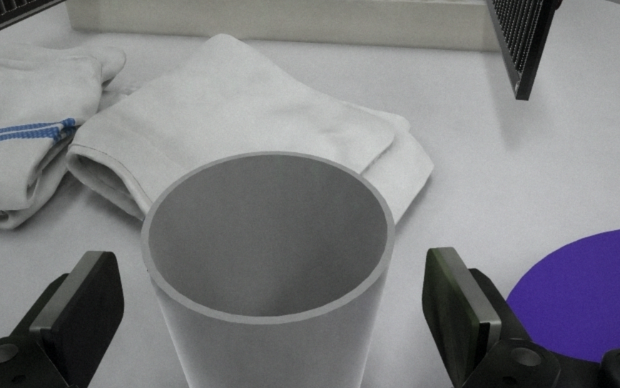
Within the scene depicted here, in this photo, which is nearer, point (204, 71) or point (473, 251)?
point (473, 251)

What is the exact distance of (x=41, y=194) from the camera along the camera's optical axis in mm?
302

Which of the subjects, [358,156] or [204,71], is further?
[204,71]

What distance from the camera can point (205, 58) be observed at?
13.47 inches

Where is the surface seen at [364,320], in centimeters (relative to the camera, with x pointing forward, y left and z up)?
(12.8, -1.4, -3.1)

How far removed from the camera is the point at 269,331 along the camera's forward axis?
0.11 metres

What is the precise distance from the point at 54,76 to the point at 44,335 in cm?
28.8

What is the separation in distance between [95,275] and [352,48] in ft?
1.40

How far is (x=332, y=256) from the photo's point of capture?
17.4 cm

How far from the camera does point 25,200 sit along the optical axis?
26.9 cm

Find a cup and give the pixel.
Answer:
(297, 274)

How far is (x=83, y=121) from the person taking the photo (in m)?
0.32

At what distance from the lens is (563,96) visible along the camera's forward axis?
430 millimetres

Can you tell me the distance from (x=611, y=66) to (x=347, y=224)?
42.9 cm

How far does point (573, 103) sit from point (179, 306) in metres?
0.40

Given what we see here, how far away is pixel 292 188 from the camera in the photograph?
0.17 m

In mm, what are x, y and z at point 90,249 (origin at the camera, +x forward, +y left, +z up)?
(284, 123, -31)

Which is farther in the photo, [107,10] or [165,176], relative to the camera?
[107,10]
